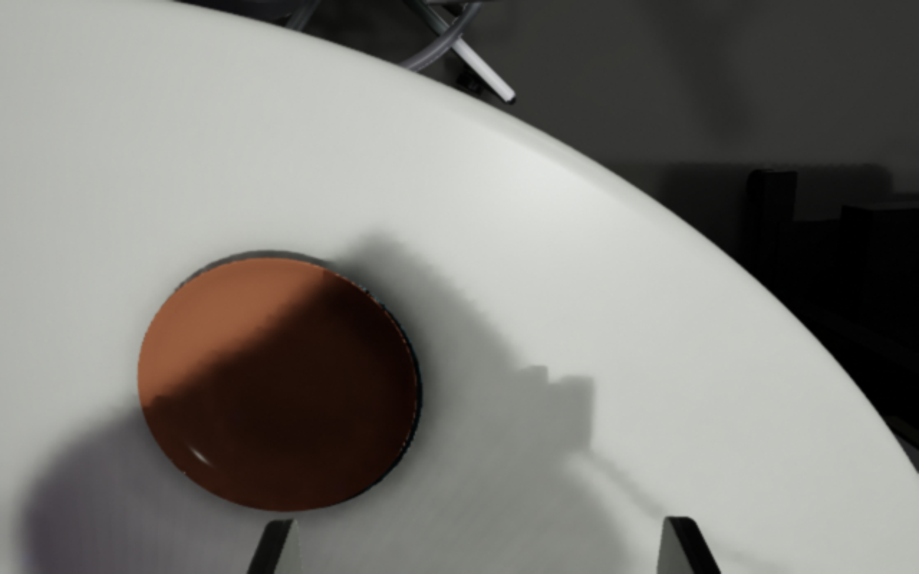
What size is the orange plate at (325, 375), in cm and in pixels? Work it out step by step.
True size ≈ 9.9 cm
Edge pixels: (137, 384), (416, 384)
Size in pixels = 416 - 137 = 279 px
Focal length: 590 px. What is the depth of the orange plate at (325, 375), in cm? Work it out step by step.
Distance = focal length × true size / size in pixels = 590 × 9.9 / 279 = 20.9 cm
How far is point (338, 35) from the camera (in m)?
1.18
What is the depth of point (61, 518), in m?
0.24
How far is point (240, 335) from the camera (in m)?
0.21
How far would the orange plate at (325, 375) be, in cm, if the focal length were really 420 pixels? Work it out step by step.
Distance = focal length × true size / size in pixels = 420 × 9.9 / 279 = 14.9 cm
